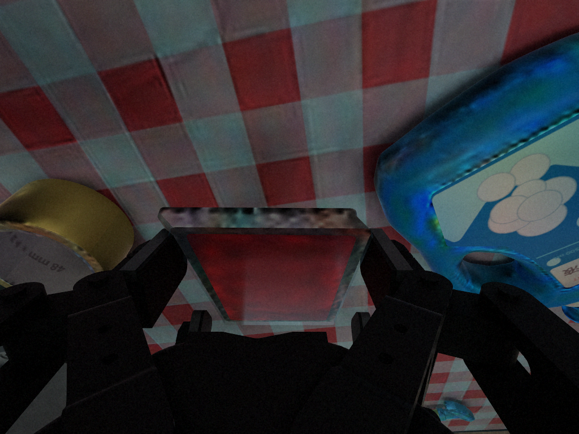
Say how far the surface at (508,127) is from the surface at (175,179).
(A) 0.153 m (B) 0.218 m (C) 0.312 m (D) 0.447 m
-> B
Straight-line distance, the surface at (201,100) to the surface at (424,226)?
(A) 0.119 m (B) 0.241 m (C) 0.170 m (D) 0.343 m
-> C
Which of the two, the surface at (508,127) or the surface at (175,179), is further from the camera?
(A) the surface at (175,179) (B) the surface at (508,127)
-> A
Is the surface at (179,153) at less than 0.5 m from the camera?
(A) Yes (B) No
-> A
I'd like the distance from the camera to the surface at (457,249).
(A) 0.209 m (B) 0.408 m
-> A
